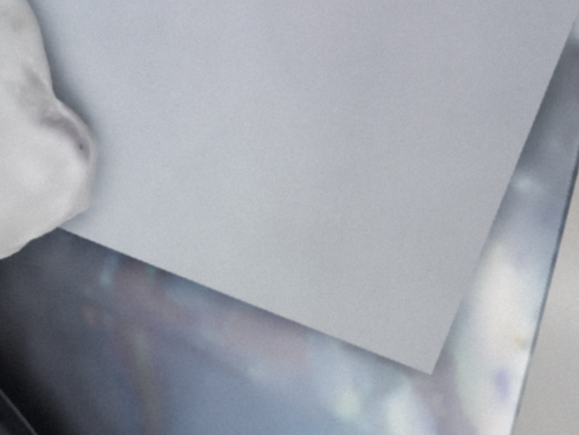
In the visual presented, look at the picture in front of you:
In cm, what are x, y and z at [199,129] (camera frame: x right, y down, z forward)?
(-2.8, -2.8, 28.1)

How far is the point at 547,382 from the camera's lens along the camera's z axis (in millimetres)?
1116

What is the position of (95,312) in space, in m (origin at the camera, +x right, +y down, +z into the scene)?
(-0.067, 0.033, 0.313)

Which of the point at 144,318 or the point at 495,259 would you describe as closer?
the point at 495,259

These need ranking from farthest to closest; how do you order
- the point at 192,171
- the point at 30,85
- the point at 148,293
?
the point at 148,293
the point at 192,171
the point at 30,85

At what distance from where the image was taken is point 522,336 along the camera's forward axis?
11.64 inches

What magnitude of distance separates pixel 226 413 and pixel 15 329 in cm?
8.0

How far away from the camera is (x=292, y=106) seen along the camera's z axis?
275mm

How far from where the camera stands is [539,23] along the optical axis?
260 mm

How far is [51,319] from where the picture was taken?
1.035 ft

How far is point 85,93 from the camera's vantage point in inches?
11.13

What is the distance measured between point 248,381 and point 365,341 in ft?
0.149

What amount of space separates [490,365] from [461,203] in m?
0.058

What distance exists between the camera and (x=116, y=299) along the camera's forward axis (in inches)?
12.21

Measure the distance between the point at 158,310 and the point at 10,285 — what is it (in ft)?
0.177

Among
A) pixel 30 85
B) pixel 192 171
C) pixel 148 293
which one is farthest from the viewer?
pixel 148 293

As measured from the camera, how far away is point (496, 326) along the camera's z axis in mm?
296

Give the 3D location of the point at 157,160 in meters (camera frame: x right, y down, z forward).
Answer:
(-0.042, -0.018, 0.286)

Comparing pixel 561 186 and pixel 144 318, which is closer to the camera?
pixel 561 186

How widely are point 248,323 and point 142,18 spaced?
0.350ft

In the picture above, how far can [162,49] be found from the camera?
0.275 m

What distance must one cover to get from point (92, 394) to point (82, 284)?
0.042m

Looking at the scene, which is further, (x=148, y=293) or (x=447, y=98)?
(x=148, y=293)
